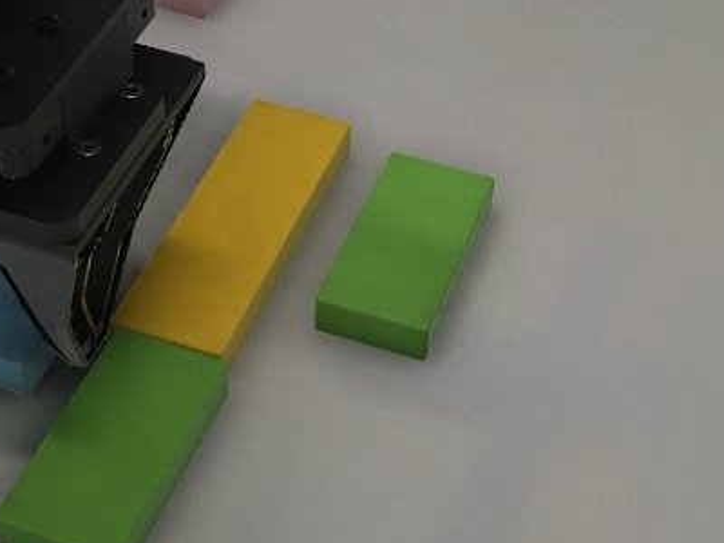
Could you estimate how far the point at (382, 426) is from the camera? (Unit: inches)
=> 14.0 inches
Which is the more distant of the orange block seen at (248, 210) and the green block seen at (95, 455)?
=> The orange block
Is the camera more than 40 inches away from the point at (286, 209)?
=> No
Estimate the true distance between the green block seen at (95, 455) and the orange block seen at (248, 210). (Unit: inches)
=> 3.5 inches
Find out if the point at (353, 243) is farther than 6 inches from the camera
=> Yes
Measure how much further back the point at (397, 370) is relative to the point at (0, 189). (Unit: inches)
=> 3.1 inches
What's the depth of the point at (625, 496) in this frame? (Unit: inches)
=> 13.5 inches
